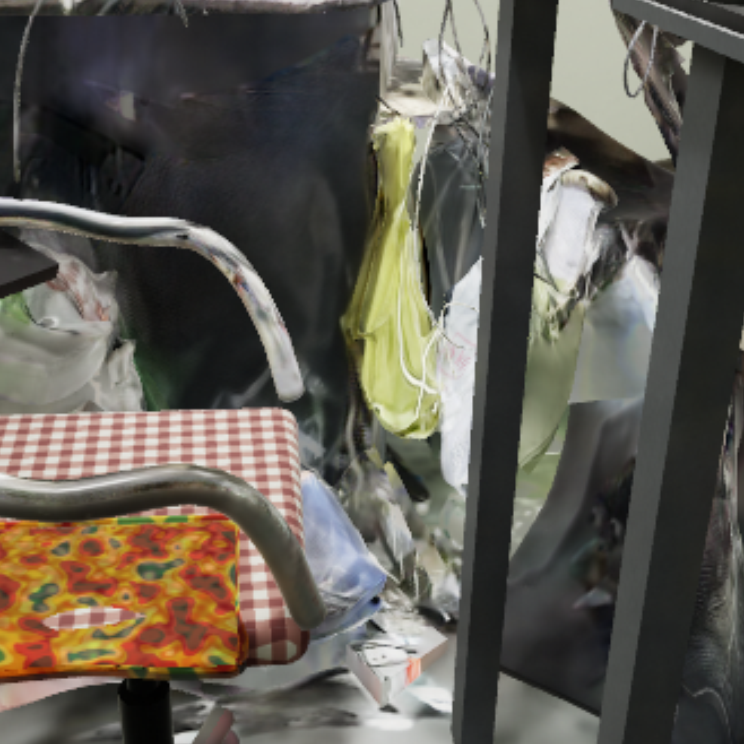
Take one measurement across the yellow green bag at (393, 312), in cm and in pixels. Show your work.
Physical span ≈ 42.6 cm
Endpoints: (393, 117), (393, 433)
Span in pixels = 433 − 117 = 316 px
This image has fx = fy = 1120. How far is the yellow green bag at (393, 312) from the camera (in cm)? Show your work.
Distance from the camera = focal length × physical span ÷ span in pixels = 1120 × 42.6 ÷ 316 = 151.0 cm
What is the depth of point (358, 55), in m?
1.435
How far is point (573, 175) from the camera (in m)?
1.494
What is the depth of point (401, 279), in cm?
148.2
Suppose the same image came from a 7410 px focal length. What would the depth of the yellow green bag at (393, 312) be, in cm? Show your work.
Distance from the camera = focal length × physical span ÷ span in pixels = 7410 × 42.6 ÷ 316 = 998.9 cm
